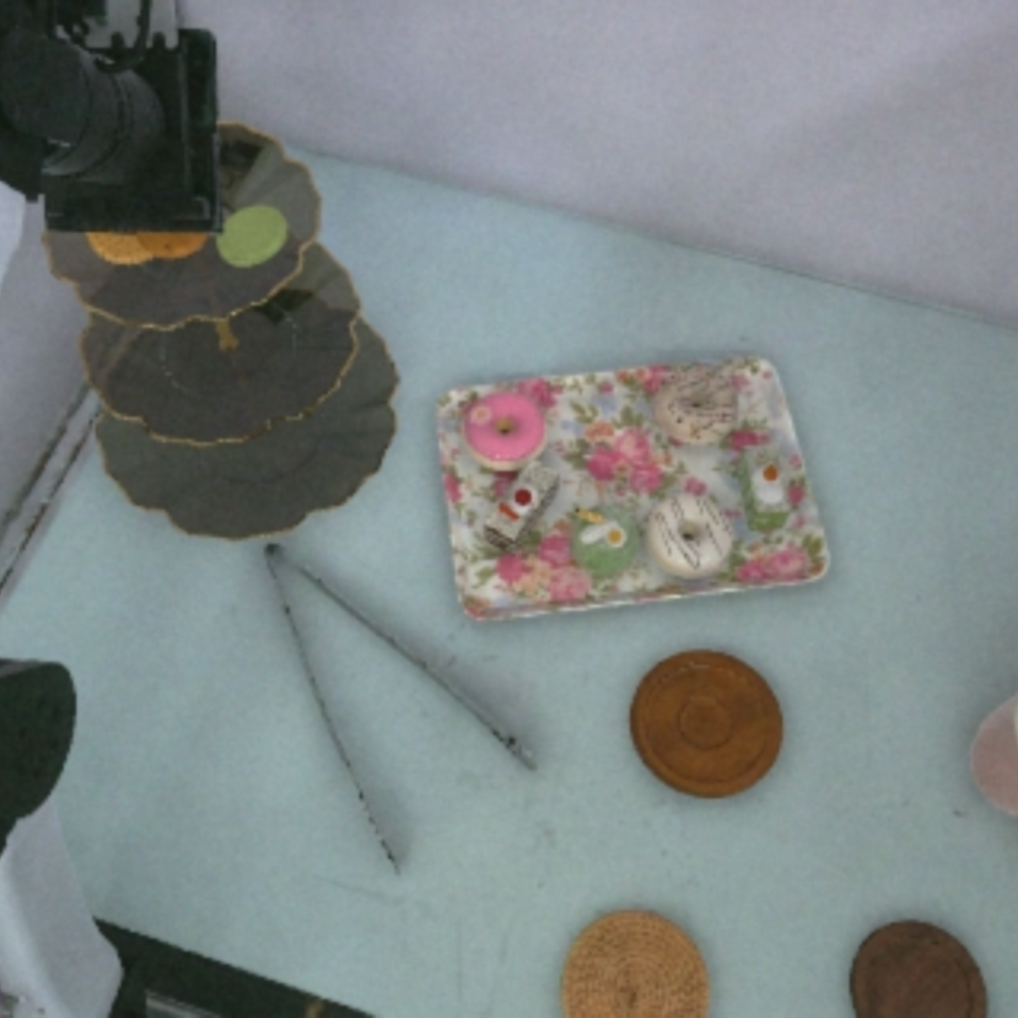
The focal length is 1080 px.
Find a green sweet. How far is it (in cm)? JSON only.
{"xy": [602, 536], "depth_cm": 84.4}
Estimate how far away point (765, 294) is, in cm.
100.0
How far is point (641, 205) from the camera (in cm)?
100.2
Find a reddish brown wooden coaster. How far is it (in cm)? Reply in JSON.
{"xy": [685, 714], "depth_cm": 81.7}
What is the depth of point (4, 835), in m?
0.44
